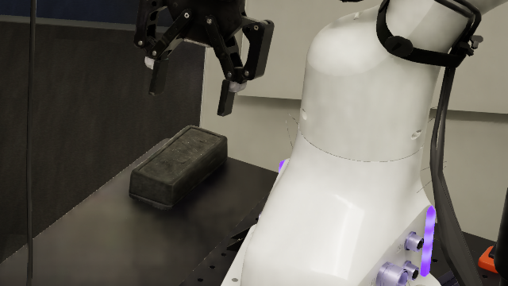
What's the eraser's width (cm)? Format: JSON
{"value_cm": 6}

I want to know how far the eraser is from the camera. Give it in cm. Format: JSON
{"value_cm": 159}

